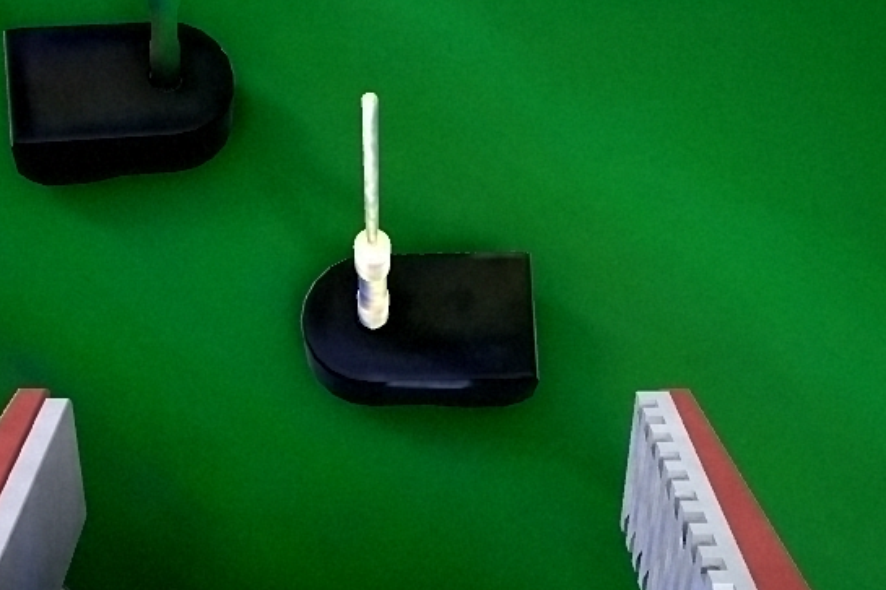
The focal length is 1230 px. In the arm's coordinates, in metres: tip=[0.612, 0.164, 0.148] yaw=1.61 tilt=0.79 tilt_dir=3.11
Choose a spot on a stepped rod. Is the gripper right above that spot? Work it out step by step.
Stepped rod: pixel (371, 321)
Where the gripper would land: (329, 557)
Offset right in the picture ≈ 0.007 m
Offset up in the picture ≈ 0.041 m
Picture right, in the arm's axes = (cos(yaw), sin(yaw)) = (cos(1.61), sin(1.61)) = (-0.039, 0.999)
Picture up, in the arm's axes = (-sin(yaw), cos(yaw)) = (-0.999, -0.039)
Move = offset right × picture right + offset up × picture up = 0.007 × (-0.039, 0.999) + 0.041 × (-0.999, -0.039) = (-0.041, 0.005) m
Goal = tip + move = (0.612, 0.164) + (-0.041, 0.005) = (0.571, 0.169) m
Length of the move = √((-0.041)² + 0.005²) = 0.041 m
Lined up (within 0.02 m)? 0.041 ≥ 0.02, so no
